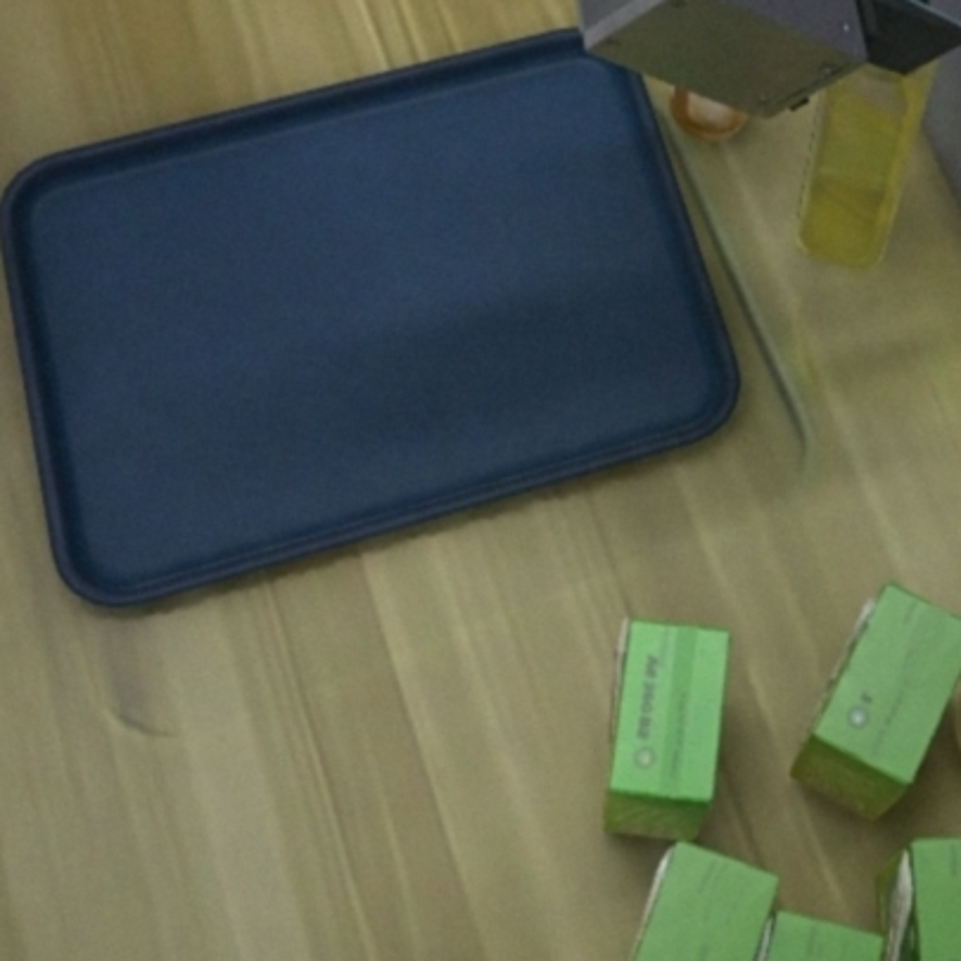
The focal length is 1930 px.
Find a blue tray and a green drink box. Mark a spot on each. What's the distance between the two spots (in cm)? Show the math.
Blue tray: pixel (480, 233), depth ~ 88.1 cm
Green drink box: pixel (653, 765), depth ~ 68.6 cm
Difference across the image ~ 20.7 cm
Depth difference = 88.1 - 68.6 = 19.5 cm
Total distance = sqrt(difference across the image**2 + depth difference**2) = sqrt(20.7**2 + 19.5**2) = 28.4 cm
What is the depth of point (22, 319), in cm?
84.0
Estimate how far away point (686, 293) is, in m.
0.872
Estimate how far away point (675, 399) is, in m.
0.852
